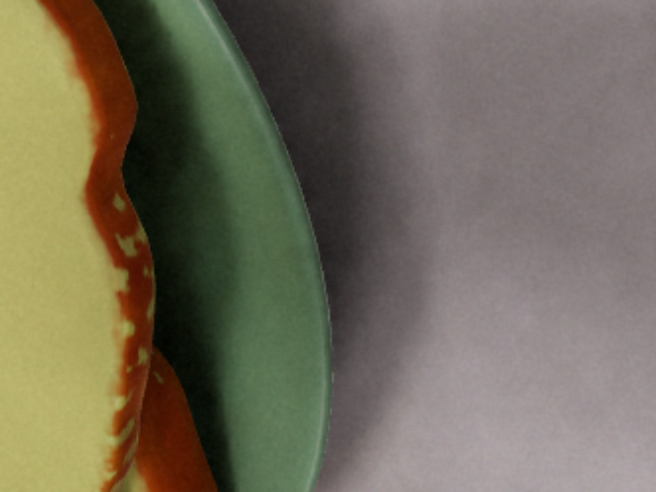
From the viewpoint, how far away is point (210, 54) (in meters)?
0.183

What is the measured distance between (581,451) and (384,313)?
0.036 meters

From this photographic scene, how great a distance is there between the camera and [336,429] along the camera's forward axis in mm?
239

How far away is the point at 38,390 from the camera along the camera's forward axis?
0.692ft

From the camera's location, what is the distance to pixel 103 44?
185 mm

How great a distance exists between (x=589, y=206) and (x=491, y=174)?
1.4 centimetres

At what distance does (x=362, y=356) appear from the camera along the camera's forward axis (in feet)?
0.745

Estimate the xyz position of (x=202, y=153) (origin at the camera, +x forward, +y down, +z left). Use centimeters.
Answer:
(20.7, -1.3, 1.8)

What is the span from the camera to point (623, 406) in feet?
0.677

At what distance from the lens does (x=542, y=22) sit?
0.593 ft

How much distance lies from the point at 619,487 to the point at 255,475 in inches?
2.17

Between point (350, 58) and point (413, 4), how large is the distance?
1.4 centimetres

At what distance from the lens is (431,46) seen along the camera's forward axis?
0.626ft

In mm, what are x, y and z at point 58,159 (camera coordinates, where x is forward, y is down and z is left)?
(190, -11, 35)

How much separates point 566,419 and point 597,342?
0.016 m

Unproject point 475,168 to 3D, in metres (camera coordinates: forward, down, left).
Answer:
(0.198, -0.010, -0.020)

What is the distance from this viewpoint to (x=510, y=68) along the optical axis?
18.7 cm
